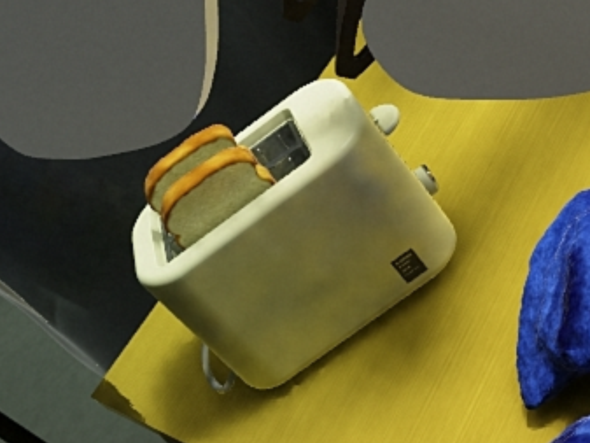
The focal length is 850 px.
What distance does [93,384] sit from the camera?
2.32 metres

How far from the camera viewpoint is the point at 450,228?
0.71m

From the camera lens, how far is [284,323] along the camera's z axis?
69.5 cm

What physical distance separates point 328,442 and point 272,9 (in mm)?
1086

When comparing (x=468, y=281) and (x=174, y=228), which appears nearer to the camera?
(x=174, y=228)

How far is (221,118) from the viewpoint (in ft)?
4.99

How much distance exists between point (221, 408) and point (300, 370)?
94 millimetres

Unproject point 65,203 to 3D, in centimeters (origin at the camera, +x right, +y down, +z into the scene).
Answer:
(-34.7, -2.7, 130.2)

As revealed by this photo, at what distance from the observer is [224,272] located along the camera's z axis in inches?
25.82

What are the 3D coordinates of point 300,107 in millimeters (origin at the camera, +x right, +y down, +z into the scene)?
(5, -95, 700)

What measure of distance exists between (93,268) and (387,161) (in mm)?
742

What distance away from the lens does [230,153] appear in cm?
62.7

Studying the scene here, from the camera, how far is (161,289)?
659 millimetres

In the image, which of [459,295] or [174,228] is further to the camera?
[459,295]

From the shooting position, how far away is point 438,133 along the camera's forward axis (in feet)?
2.78

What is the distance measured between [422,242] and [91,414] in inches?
68.32
